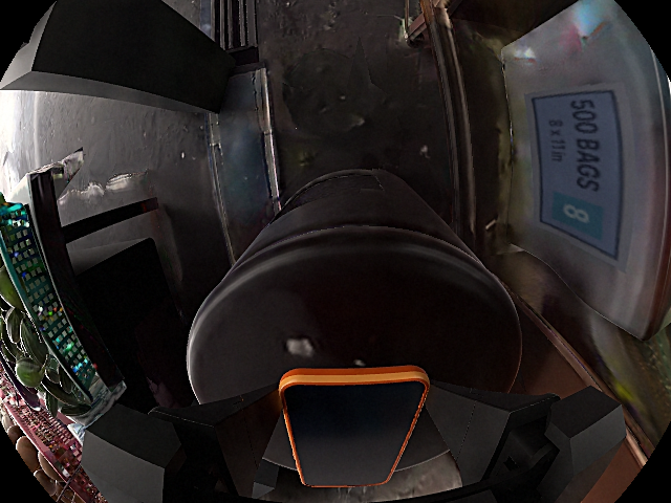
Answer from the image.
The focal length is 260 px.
Give me the range from the camera to the surface at column 320, row 373.
(A) 19.6 centimetres
(B) 11.7 centimetres
(B) 11.7 centimetres

what is distance between the orange cased mobile phone located at column 331, row 416 and the surface at column 360, row 333
(A) 10.7 centimetres
(B) 5.2 centimetres
(B) 5.2 centimetres

What's the distance from my viewpoint to the orange cased mobile phone located at column 331, row 416?
(A) 19.4 centimetres
(B) 7.9 centimetres
(C) 12.4 centimetres
(C) 12.4 centimetres

Looking at this photo, is the surface at column 322, row 428 farther from the camera than the surface at column 209, row 349?
(A) No
(B) Yes
(A) No

Does the surface at column 360, row 333 or the surface at column 451, row 422 sit farther from the camera?
(A) the surface at column 360, row 333
(B) the surface at column 451, row 422
(A) the surface at column 360, row 333

So which is further, the surface at column 319, row 491 or the surface at column 483, row 283?
(A) the surface at column 483, row 283
(B) the surface at column 319, row 491
(B) the surface at column 319, row 491

